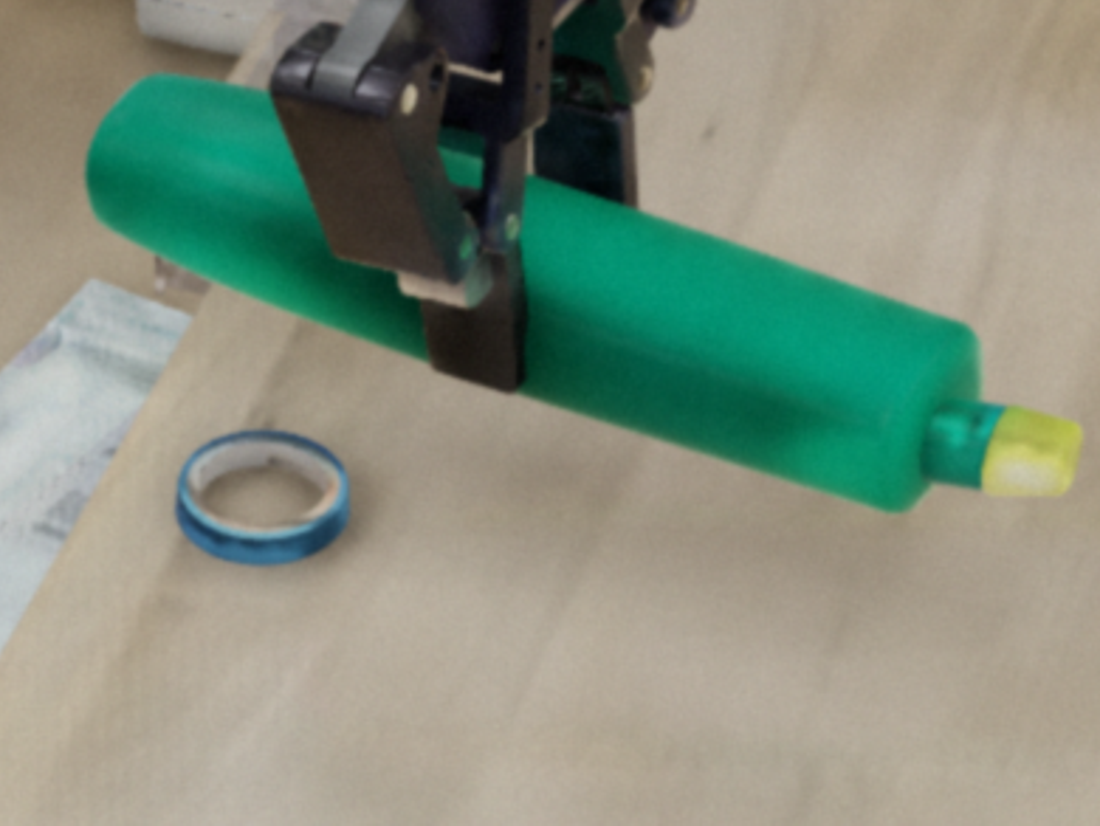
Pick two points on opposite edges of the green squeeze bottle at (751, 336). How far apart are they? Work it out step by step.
Real size ≈ 4.5 cm
Edges: (712, 459), (778, 256)
Apparent size = sqrt((778 - 712)^2 + (459 - 256)^2) = 213 px
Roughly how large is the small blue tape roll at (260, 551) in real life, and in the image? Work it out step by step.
Real size ≈ 3.7 cm
Edges: (175, 498), (349, 498)
Apparent size = 349 - 175 = 174 px
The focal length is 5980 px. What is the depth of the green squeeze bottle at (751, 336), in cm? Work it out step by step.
Depth = focal length * real size / apparent size = 5980 * 4.5 / 213 = 126.3 cm
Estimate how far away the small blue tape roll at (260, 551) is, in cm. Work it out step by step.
Depth = focal length * real size / apparent size = 5980 * 3.7 / 174 = 127.2 cm
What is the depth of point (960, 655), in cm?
126.0
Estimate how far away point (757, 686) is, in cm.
125.0
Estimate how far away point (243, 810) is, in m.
1.22
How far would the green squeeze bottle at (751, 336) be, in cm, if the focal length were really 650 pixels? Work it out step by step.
Depth = focal length * real size / apparent size = 650 * 4.5 / 213 = 13.7 cm
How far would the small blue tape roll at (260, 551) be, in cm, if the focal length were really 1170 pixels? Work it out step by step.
Depth = focal length * real size / apparent size = 1170 * 3.7 / 174 = 24.9 cm
